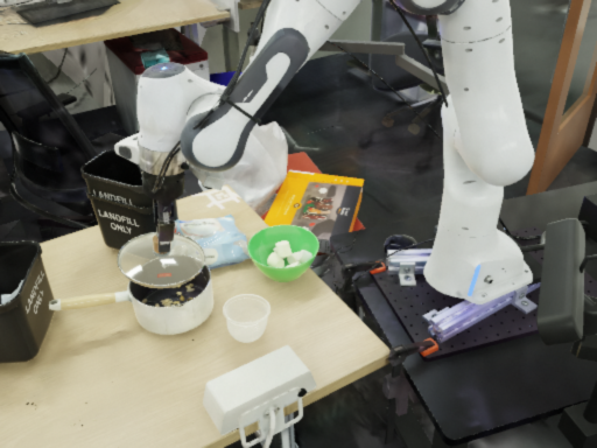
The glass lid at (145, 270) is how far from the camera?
About 1125 millimeters.
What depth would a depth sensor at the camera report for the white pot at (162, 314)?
The white pot at (162, 314) sits about 1151 millimeters away.
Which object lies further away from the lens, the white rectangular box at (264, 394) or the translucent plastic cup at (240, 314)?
The translucent plastic cup is the farther one.
